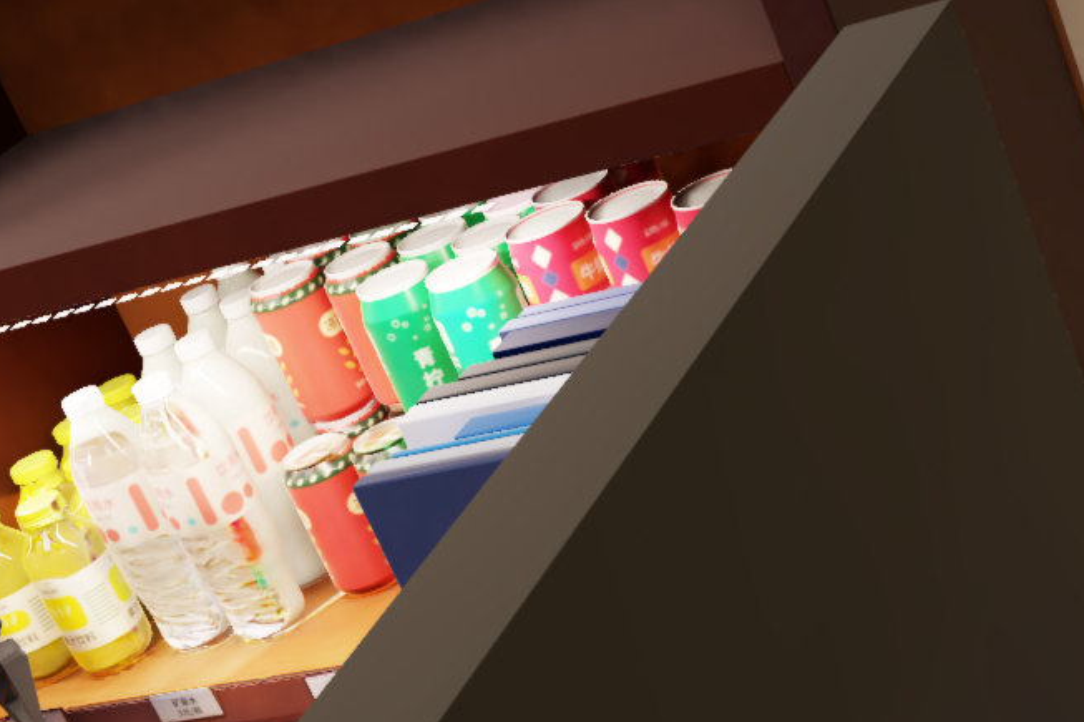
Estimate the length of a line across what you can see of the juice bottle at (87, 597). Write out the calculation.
Real size ≈ 13.2 cm
Opposite edges: (44, 521), (125, 663)
Size in the image = √((125 − 44)² + (663 − 521)²) = 163 px
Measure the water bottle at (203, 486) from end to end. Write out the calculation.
Real size ≈ 20.4 cm
Opposite edges: (160, 400), (276, 632)
Size in the image = √((276 − 160)² + (632 − 400)²) = 259 px
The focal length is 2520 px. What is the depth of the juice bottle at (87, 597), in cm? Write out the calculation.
Depth = focal length × real size ÷ size in the image = 2520 × 13.2 ÷ 163 = 204.1 cm
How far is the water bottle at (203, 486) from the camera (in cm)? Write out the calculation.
Depth = focal length × real size ÷ size in the image = 2520 × 20.4 ÷ 259 = 198.5 cm
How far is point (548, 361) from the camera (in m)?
1.526
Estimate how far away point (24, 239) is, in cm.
185.4
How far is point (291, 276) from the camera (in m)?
1.973
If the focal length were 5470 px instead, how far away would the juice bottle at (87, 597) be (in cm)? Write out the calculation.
Depth = focal length × real size ÷ size in the image = 5470 × 13.2 ÷ 163 = 443.0 cm
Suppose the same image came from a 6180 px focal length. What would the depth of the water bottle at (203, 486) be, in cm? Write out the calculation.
Depth = focal length × real size ÷ size in the image = 6180 × 20.4 ÷ 259 = 486.8 cm
